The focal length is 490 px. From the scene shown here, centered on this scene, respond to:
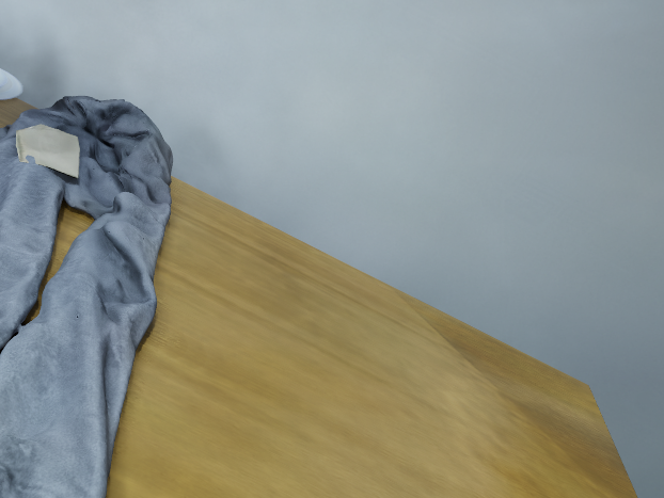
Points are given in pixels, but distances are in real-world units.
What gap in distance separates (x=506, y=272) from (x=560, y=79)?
16.19 inches

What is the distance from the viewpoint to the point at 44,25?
3.257 feet

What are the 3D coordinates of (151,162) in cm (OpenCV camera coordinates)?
(-32.0, -15.3, 85.6)

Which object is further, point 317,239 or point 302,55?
point 317,239

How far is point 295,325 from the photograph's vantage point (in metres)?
0.761

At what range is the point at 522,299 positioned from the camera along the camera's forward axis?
3.742ft

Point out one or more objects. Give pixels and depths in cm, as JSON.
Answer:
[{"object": "grey sweatpants", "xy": [40, 405], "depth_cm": 47.8}]

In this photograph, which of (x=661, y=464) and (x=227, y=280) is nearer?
(x=227, y=280)

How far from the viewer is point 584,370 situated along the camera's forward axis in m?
1.205

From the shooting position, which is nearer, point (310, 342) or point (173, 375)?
point (173, 375)

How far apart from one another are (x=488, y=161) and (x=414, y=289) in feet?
1.098

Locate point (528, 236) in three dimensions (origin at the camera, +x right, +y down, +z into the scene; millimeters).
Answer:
(416, -27, 1071)

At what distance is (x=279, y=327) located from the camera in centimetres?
74.0

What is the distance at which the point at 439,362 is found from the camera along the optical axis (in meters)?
0.856

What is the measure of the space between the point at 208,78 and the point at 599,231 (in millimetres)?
865

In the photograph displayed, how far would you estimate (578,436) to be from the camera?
86.2 cm

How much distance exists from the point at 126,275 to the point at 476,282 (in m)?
0.777

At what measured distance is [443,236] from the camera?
1.095 meters
